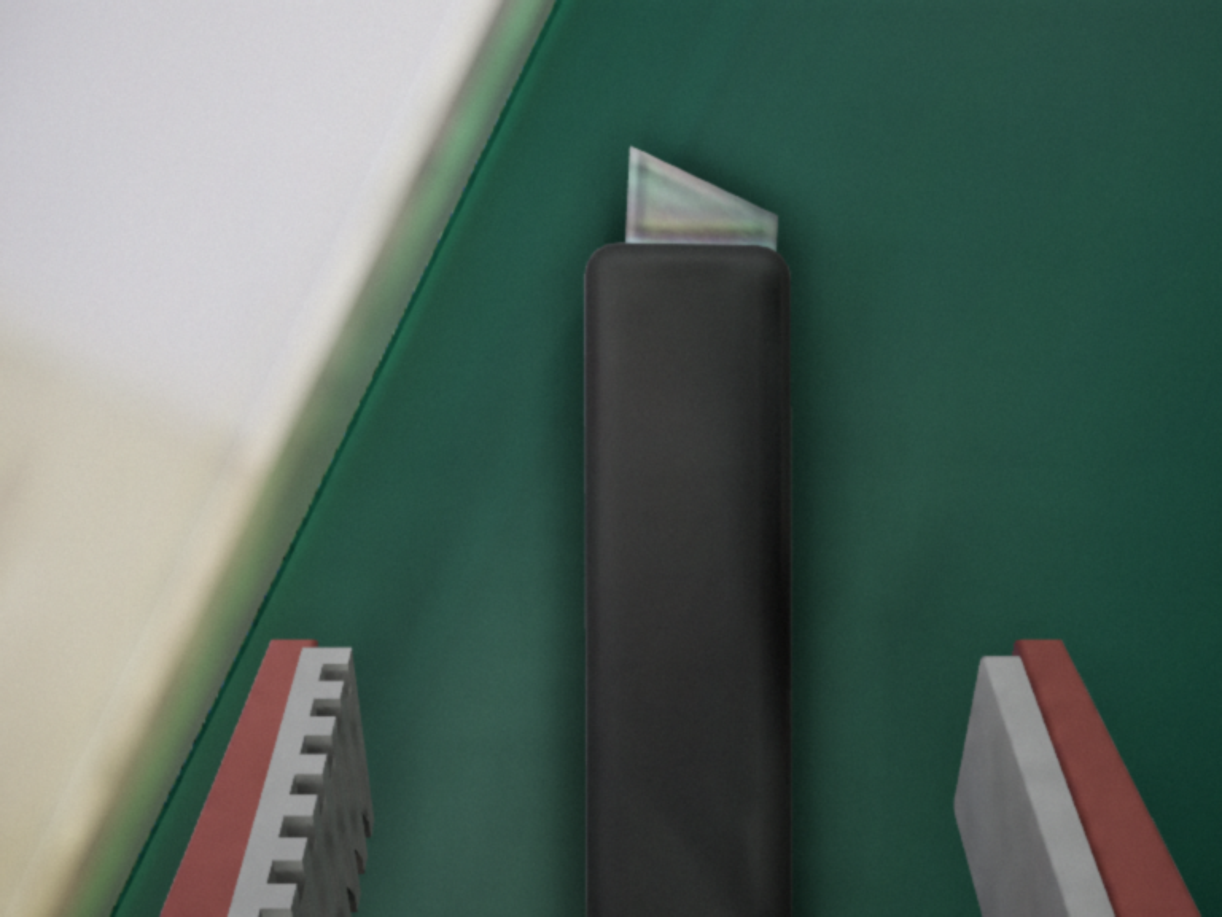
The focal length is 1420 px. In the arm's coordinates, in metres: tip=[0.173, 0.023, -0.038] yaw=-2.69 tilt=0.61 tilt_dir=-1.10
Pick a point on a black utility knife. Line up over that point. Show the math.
Black utility knife: at (713, 384)
Spot straight below the gripper: (657, 680)
Gap right in the image ≈ 0.006 m
Gap up in the image ≈ 0.033 m
Image right, in the arm's axes = (cos(yaw), sin(yaw)) = (cos(-2.69), sin(-2.69)) = (-0.900, -0.436)
Image up, in the arm's axes = (-sin(yaw), cos(yaw)) = (0.436, -0.900)
Move = gap right × image right + gap up × image up = 0.006 × (-0.900, -0.436) + 0.033 × (0.436, -0.900) = (0.009, -0.032) m
Goal = tip + move = (0.173, 0.023) + (0.009, -0.032) = (0.182, -0.009) m
Length of the move = √(0.009² + (-0.032)²) = 0.033 m
Lined up before moving (within 0.02 m)? 0.033 ≥ 0.02, so no
